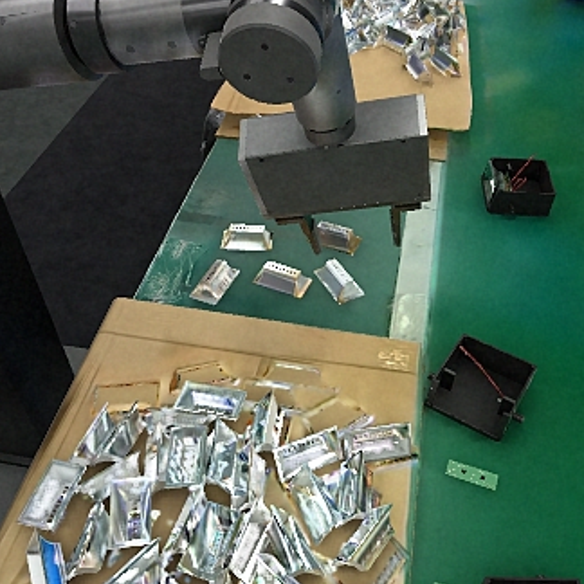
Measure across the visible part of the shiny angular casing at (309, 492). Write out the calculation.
Real span ≈ 6.2 cm
Opposite edges: (298, 470), (329, 531)
Span in pixels = sqrt((329 - 298)^2 + (531 - 470)^2) = 68 px
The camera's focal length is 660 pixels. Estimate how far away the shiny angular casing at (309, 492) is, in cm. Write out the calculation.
Depth = focal length * real span / span in pixels = 660 * 6.2 / 68 = 60.2 cm
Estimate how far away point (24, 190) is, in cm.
213.6
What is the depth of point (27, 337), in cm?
120.3
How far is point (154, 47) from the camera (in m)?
0.39
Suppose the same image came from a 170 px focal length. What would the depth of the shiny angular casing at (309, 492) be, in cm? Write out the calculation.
Depth = focal length * real span / span in pixels = 170 * 6.2 / 68 = 15.5 cm
